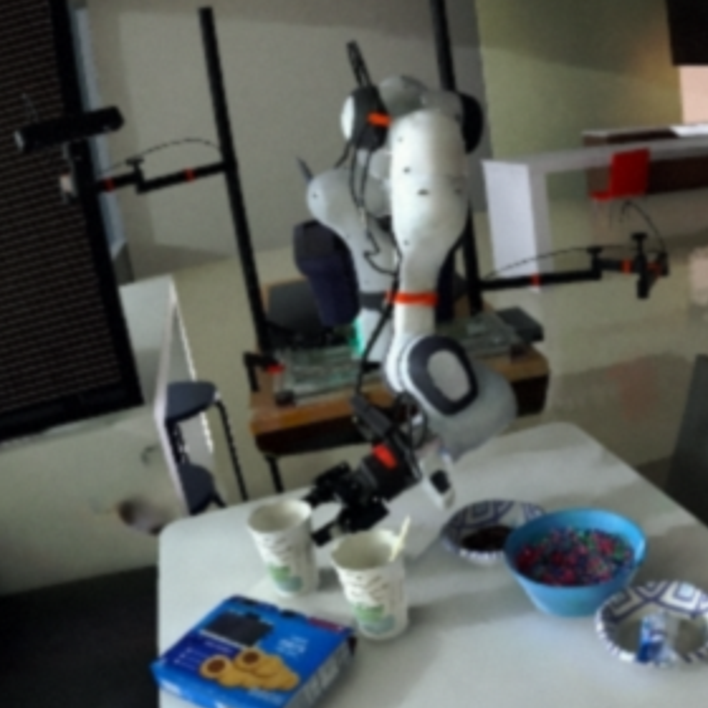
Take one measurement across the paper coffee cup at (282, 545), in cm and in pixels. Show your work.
Physical size: about 13.5 cm
Endpoints: (277, 500), (289, 598)
Size in pixels = sqrt((289 - 277)^2 + (598 - 500)^2) = 99 px
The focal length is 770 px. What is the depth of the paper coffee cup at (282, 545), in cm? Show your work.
Depth = focal length * physical size / size in pixels = 770 * 13.5 / 99 = 105.0 cm
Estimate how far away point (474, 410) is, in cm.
104.7
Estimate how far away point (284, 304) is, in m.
2.217
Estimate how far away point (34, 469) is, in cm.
146.5
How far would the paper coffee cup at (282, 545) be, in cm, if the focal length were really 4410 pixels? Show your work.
Depth = focal length * physical size / size in pixels = 4410 * 13.5 / 99 = 601.4 cm
